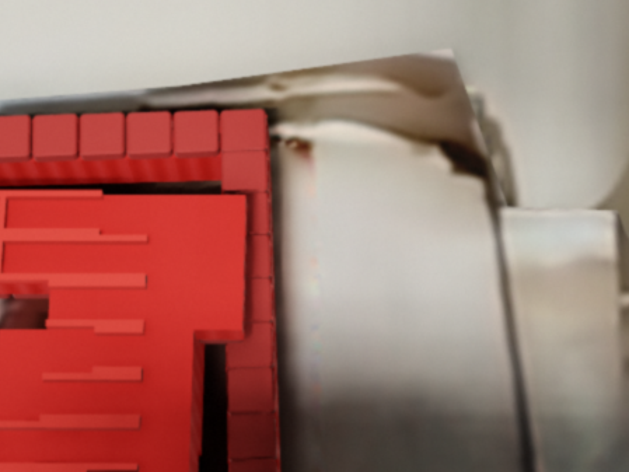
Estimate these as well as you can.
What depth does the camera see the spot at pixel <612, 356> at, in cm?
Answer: 25.5
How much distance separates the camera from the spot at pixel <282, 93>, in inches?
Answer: 10.7
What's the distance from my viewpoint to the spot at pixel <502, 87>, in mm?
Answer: 276
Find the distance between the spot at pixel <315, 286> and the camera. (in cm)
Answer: 25.9
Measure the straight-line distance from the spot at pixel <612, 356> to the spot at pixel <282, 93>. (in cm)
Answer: 6.9
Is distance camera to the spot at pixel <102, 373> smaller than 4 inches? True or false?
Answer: false
